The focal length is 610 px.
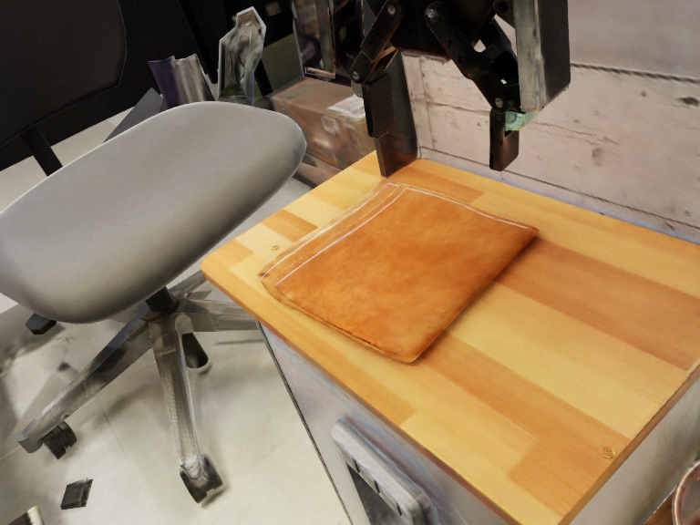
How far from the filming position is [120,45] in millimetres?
1109

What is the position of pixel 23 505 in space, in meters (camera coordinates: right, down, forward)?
(-0.624, 0.464, 1.162)

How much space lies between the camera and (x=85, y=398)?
1.21m

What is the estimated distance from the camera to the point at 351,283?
0.49 meters

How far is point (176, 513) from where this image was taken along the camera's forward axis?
1.06 m

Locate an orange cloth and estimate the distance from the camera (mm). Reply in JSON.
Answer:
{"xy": [351, 280], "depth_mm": 489}

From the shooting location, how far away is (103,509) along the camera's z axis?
43.62 inches

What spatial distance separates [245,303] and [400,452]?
0.573 ft

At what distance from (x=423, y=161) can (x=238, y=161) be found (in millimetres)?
349

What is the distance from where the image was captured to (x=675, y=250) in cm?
43.6

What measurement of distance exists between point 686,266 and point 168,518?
94.9 centimetres

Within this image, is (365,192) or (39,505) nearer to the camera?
(365,192)

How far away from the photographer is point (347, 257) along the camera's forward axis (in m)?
0.52

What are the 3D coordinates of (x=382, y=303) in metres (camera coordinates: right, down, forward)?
(0.024, 0.031, 0.457)

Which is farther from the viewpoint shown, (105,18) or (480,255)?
(105,18)

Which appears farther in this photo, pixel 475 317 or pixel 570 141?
pixel 570 141

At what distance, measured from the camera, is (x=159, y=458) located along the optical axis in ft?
3.84

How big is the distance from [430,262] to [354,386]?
0.411 feet
